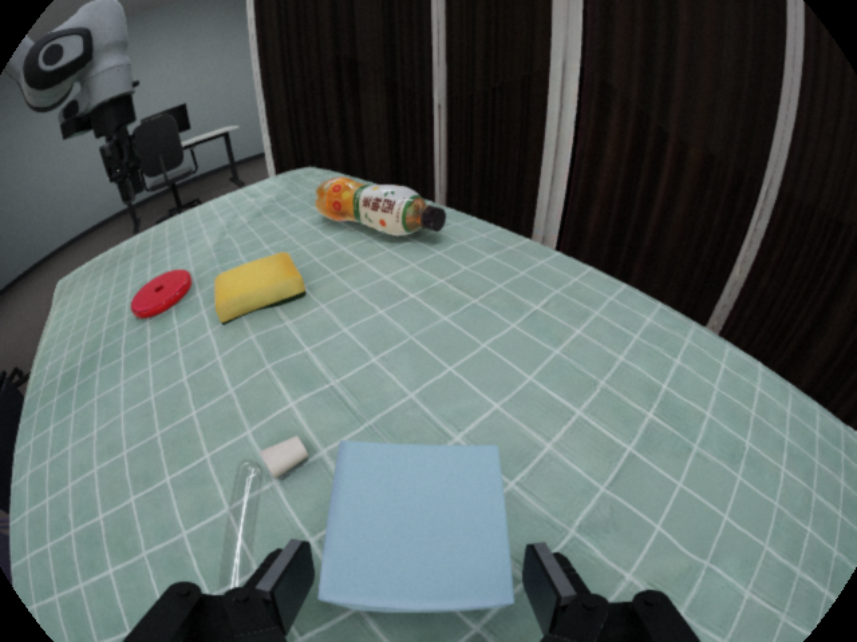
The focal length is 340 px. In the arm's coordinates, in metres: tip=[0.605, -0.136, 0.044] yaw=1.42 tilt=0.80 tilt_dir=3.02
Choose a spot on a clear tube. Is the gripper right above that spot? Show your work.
Clear tube: pixel (240, 546)
Where the gripper would land: (422, 573)
Offset right in the image ≈ -0.098 m
Offset up in the image ≈ 0.000 m
Image right, in the arm's axes = (cos(yaw), sin(yaw)) = (cos(1.42), sin(1.42)) = (0.150, 0.989)
Image up, in the arm's axes = (-sin(yaw), cos(yaw)) = (-0.989, 0.150)
Move = offset right × image right + offset up × image up = -0.098 × (0.150, 0.989) + 0.000 × (-0.989, 0.150) = (-0.015, -0.097) m
New position = tip + move = (0.605, -0.136) + (-0.015, -0.097) = (0.590, -0.233) m
Length of the move = √((-0.015)² + (-0.097)²) = 0.098 m
Lined up (within 0.02 m)? 0.098 ≥ 0.02, so no
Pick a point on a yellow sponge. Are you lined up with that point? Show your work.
Yellow sponge: pixel (244, 294)
Where the gripper would land: (422, 573)
Offset right in the image ≈ -0.178 m
Offset up in the image ≈ 0.220 m
Image right, in the arm's axes = (cos(yaw), sin(yaw)) = (cos(1.42), sin(1.42)) = (0.150, 0.989)
Image up, in the arm's axes = (-sin(yaw), cos(yaw)) = (-0.989, 0.150)
Move = offset right × image right + offset up × image up = -0.178 × (0.150, 0.989) + 0.220 × (-0.989, 0.150) = (-0.244, -0.143) m
New position = tip + move = (0.605, -0.136) + (-0.244, -0.143) = (0.361, -0.279) m
Length of the move = √((-0.244)² + (-0.143)²) = 0.283 m
Lined up (within 0.02 m)? 0.283 ≥ 0.02, so no
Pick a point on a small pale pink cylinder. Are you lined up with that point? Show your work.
Small pale pink cylinder: pixel (280, 458)
Where the gripper would land: (422, 573)
Offset right in the image ≈ -0.087 m
Offset up in the image ≈ 0.061 m
Image right, in the arm's axes = (cos(yaw), sin(yaw)) = (cos(1.42), sin(1.42)) = (0.150, 0.989)
Image up, in the arm's axes = (-sin(yaw), cos(yaw)) = (-0.989, 0.150)
Move = offset right × image right + offset up × image up = -0.087 × (0.150, 0.989) + 0.061 × (-0.989, 0.150) = (-0.073, -0.077) m
New position = tip + move = (0.605, -0.136) + (-0.073, -0.077) = (0.532, -0.213) m
Length of the move = √((-0.073)² + (-0.077)²) = 0.106 m
Lined up (within 0.02 m)? 0.106 ≥ 0.02, so no
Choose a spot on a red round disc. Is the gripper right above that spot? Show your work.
Red round disc: pixel (181, 281)
Where the gripper would land: (422, 573)
Offset right in the image ≈ -0.318 m
Offset up in the image ≈ 0.281 m
Image right, in the arm's axes = (cos(yaw), sin(yaw)) = (cos(1.42), sin(1.42)) = (0.150, 0.989)
Image up, in the arm's axes = (-sin(yaw), cos(yaw)) = (-0.989, 0.150)
Move = offset right × image right + offset up × image up = -0.318 × (0.150, 0.989) + 0.281 × (-0.989, 0.150) = (-0.326, -0.272) m
New position = tip + move = (0.605, -0.136) + (-0.326, -0.272) = (0.279, -0.408) m
Length of the move = √((-0.326)² + (-0.272)²) = 0.425 m
Lined up (within 0.02 m)? 0.425 ≥ 0.02, so no
